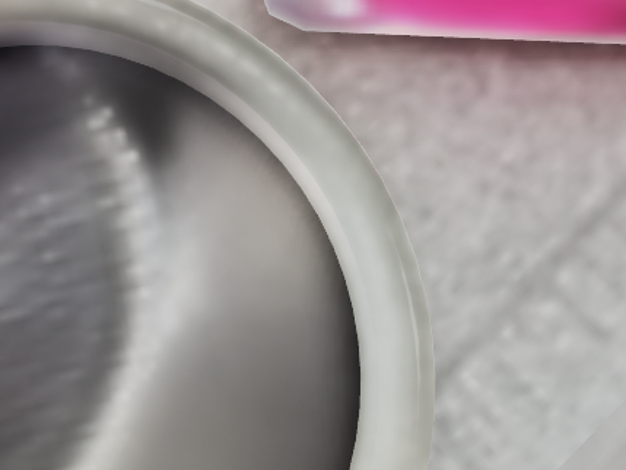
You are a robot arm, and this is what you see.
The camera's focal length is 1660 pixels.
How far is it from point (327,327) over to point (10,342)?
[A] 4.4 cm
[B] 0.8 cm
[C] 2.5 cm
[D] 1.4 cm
C
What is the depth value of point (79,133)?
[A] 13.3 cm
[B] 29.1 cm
A
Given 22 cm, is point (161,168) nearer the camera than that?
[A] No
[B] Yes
B
